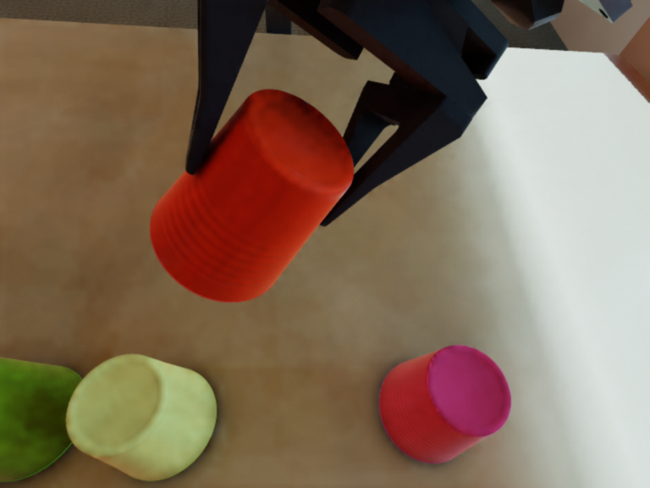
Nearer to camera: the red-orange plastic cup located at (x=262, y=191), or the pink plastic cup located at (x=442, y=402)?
red-orange plastic cup

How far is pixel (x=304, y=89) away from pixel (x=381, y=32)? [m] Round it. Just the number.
0.43

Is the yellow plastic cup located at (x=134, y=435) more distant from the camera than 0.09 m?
Yes.

